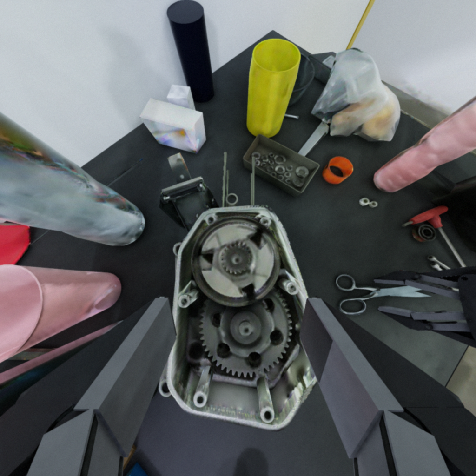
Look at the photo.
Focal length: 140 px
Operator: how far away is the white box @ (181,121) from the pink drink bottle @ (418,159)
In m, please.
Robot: ~0.424m.
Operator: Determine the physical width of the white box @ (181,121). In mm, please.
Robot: ~83mm.
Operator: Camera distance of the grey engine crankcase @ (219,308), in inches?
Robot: ~5.7in.
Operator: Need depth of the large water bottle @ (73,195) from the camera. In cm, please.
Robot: ~15.7cm.
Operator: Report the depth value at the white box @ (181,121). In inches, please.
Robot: ~10.9in.
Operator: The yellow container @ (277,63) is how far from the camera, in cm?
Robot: ~26.6cm.
